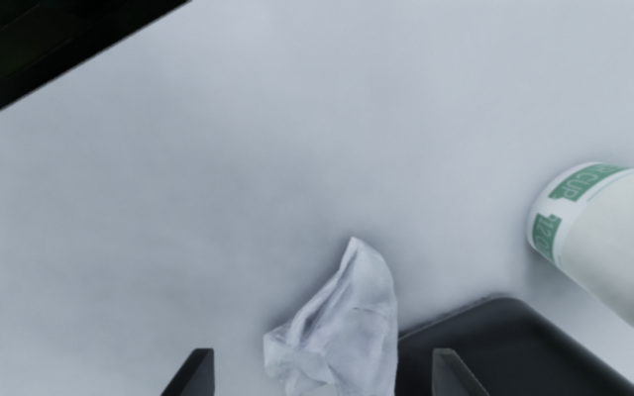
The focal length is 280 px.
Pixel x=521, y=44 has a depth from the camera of one hundred nineteen millimetres.
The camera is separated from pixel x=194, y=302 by one hundred forty-three millimetres.
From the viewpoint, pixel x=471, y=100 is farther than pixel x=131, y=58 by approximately twenty-eight millimetres.
